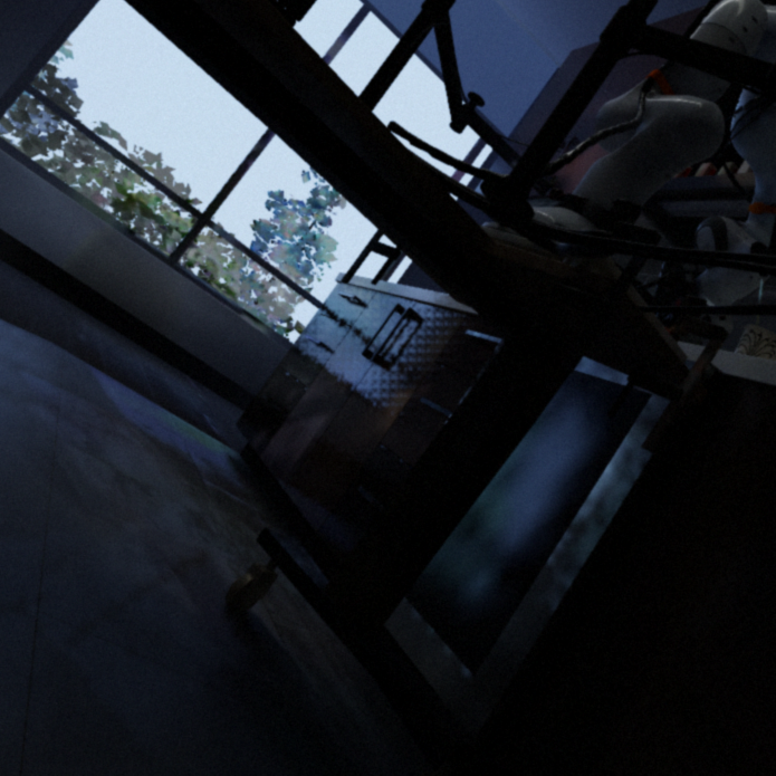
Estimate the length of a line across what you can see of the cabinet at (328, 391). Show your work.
Physical span ≈ 72.6 cm
Opposite edges: (271, 473), (396, 297)
Apparent span = sqrt((396 - 271)^2 + (473 - 297)^2) = 216 px
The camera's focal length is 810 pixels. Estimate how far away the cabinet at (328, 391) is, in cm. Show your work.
Depth = focal length * physical span / apparent span = 810 * 72.6 / 216 = 272.2 cm
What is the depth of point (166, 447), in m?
2.540
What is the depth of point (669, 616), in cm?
119.1
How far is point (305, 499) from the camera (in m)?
2.387
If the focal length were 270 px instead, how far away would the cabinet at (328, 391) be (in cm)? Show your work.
Depth = focal length * physical span / apparent span = 270 * 72.6 / 216 = 90.8 cm
